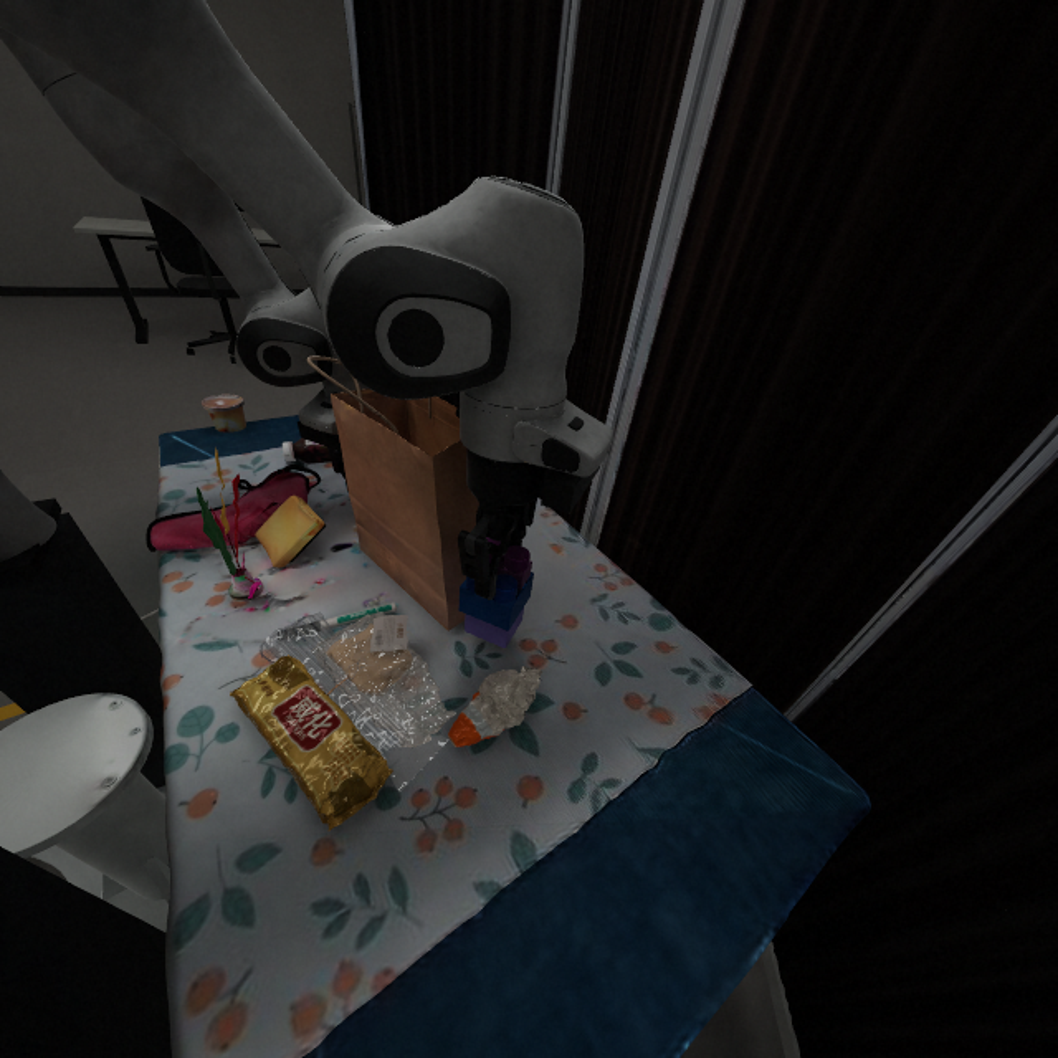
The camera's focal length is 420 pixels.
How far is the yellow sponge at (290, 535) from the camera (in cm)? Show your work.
Physical size ~ 7.2 cm
Opposite edges: (271, 516), (304, 549)
Size in the image = sqrt((304 - 271)**2 + (549 - 516)**2) = 47 px
Depth = focal length * physical size / size in the image = 420 * 7.2 / 47 = 64.3 cm
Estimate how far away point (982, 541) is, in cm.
54.4
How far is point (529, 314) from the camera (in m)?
0.280
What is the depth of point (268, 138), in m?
0.262
